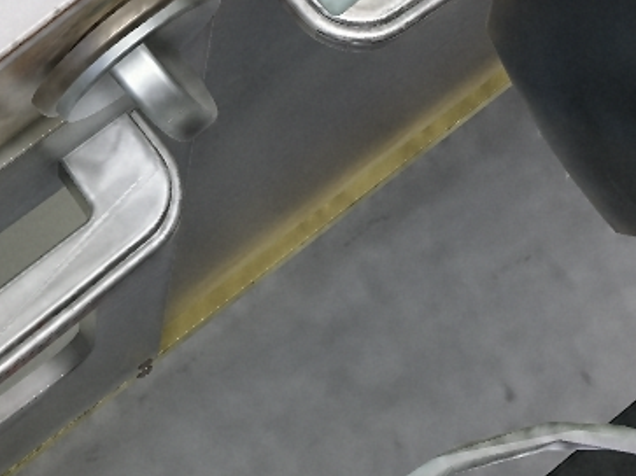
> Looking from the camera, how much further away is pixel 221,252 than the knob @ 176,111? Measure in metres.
0.44 meters.
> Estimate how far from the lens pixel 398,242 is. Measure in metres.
1.58 meters.
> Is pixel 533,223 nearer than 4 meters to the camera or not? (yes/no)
Yes.
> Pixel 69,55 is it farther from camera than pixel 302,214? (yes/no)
No.
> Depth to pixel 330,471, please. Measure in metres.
1.56 meters.
